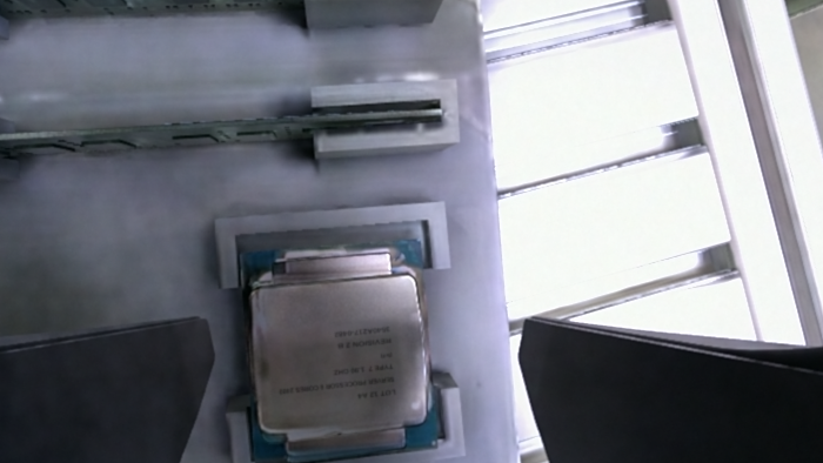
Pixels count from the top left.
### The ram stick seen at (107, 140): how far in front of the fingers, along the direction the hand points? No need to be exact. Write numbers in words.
three centimetres

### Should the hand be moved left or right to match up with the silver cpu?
left

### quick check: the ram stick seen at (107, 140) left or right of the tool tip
left

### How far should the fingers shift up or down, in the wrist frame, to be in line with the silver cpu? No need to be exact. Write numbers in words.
down: two centimetres

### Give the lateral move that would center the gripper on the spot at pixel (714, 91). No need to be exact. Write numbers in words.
right: eleven centimetres

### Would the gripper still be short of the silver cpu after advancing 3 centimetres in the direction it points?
no

